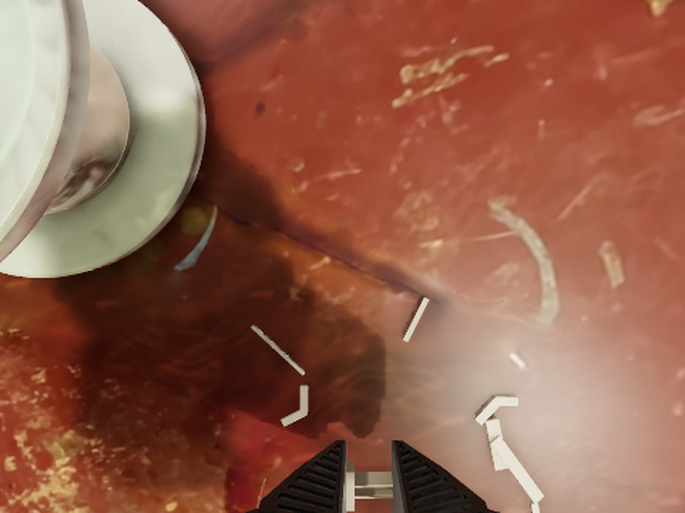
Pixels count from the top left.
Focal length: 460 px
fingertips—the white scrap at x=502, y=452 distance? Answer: My estimate: 6.6 centimetres.
